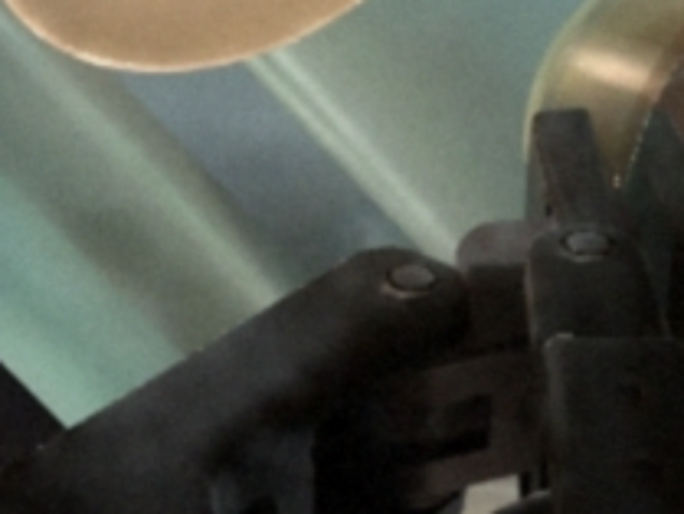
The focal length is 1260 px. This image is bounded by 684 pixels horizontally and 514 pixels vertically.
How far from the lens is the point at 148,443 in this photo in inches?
3.86

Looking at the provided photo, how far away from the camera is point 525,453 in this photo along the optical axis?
0.416ft

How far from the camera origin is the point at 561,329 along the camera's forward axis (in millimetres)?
111

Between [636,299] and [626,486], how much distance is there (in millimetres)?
32

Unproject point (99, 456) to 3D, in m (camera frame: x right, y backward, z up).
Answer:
(-0.018, -0.097, -0.015)

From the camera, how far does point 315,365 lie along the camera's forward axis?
108mm

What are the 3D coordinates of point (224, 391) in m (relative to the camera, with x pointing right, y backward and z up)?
(-0.010, -0.104, -0.011)

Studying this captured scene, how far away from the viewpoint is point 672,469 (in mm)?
88

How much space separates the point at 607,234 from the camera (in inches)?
4.97

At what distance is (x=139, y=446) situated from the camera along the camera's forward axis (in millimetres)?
98

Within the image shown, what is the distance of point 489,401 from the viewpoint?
122 mm

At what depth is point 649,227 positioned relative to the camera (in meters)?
0.145

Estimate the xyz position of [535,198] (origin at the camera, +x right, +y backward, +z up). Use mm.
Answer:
(25, -160, 8)
